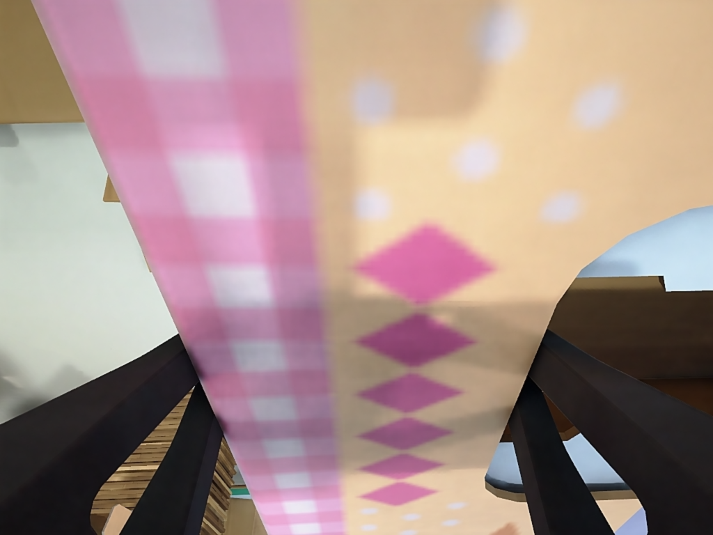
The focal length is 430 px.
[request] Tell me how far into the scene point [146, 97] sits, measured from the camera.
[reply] 0.052 meters
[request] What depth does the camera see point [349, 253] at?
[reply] 0.070 meters
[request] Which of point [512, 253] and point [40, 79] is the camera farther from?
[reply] point [40, 79]
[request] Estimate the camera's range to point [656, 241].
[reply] 0.081 meters
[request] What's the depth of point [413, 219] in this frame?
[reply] 0.066 meters
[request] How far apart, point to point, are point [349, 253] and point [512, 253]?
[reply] 0.027 meters
